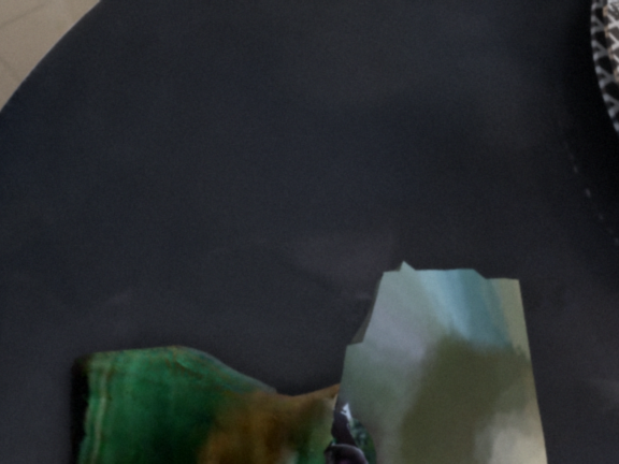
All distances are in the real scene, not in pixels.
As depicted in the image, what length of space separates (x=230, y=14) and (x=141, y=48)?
0.148 ft

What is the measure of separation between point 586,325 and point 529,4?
0.167 meters

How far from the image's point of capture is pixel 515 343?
0.956 feet

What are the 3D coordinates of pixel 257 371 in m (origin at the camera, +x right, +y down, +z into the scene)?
(-0.019, 0.050, 0.352)

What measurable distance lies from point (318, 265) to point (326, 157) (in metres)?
0.050

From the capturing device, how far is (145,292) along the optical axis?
1.162 ft

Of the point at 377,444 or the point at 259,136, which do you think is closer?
the point at 377,444

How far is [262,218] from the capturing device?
1.253ft

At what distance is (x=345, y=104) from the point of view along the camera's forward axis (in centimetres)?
41.9

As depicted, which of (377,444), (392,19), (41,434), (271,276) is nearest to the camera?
(377,444)

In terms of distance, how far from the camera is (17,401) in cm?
32.4

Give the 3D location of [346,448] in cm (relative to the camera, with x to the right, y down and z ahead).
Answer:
(0.9, 5.1, 23.2)

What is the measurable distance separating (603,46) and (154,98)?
20.4cm

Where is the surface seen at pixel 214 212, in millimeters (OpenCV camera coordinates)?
(-36, -8, 377)

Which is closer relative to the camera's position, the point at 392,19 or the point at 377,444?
the point at 377,444

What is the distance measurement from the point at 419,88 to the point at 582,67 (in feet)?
0.290

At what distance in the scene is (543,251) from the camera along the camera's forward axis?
0.411 m

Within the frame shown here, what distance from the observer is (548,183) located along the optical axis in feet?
1.408

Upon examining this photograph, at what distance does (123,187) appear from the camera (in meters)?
0.372

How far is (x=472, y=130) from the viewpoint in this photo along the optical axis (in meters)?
0.431

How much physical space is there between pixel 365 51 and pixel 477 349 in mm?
194

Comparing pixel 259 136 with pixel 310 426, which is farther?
pixel 259 136

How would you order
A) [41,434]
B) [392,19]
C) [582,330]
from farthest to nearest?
[392,19] → [582,330] → [41,434]
